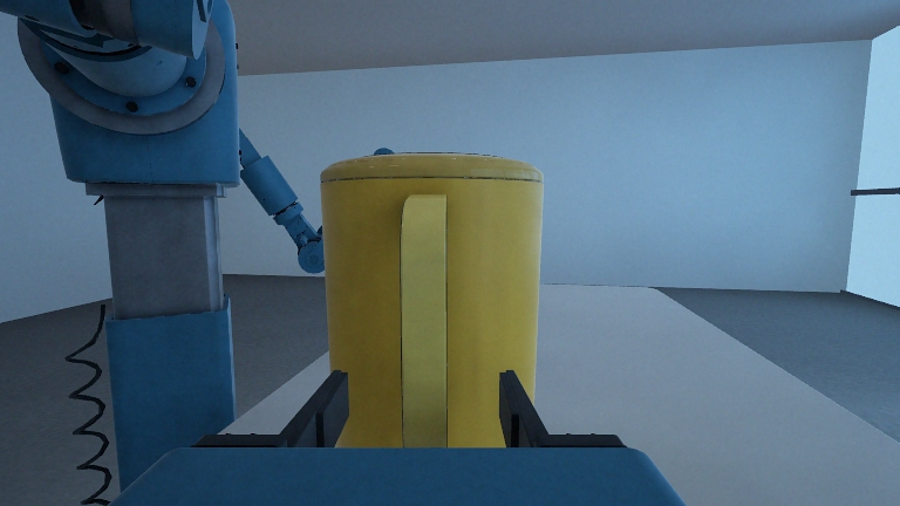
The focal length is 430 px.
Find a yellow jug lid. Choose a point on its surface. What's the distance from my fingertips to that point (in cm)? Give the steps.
Where the fingertips would meet: pixel (423, 393), depth ≈ 20.7 cm
Yellow jug lid: pixel (402, 163), depth ≈ 22.2 cm
Ahead = object depth − fingertip depth = 22.2 − 20.7 = 1.5 cm
Right of the fingertips ≈ -1.2 cm
Down from the fingertips ≈ -11.4 cm
Distance = √(ahead² + right² + down²) = √(1.5² + (-1.2)² + (-11.4)²) = 11.6 cm
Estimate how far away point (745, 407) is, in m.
0.514
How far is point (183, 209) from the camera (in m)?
0.578
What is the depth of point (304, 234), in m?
1.067
